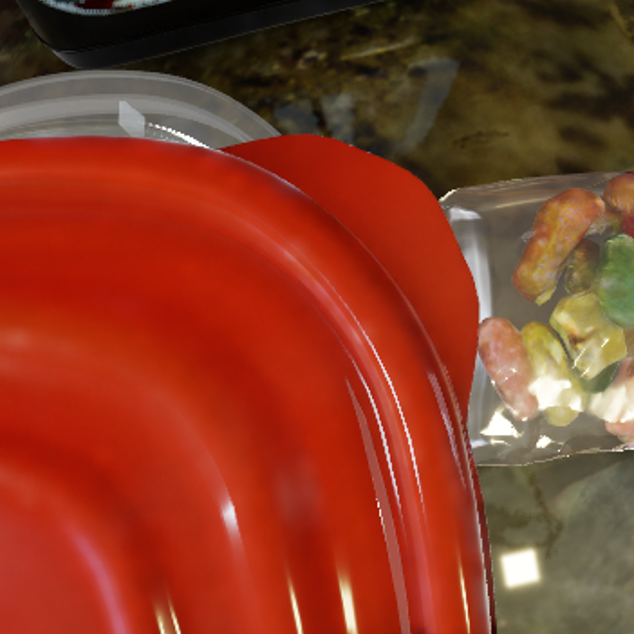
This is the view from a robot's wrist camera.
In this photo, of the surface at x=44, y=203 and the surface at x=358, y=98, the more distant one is the surface at x=358, y=98.
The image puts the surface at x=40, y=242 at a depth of 3.1 in.
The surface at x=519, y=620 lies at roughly 5.6 in from the camera.
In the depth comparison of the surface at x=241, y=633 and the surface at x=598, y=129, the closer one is the surface at x=241, y=633.
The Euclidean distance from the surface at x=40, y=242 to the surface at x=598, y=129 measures 6.1 in.
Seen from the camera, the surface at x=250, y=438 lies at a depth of 2.6 in.
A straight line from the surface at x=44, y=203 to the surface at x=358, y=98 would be 4.5 in long.
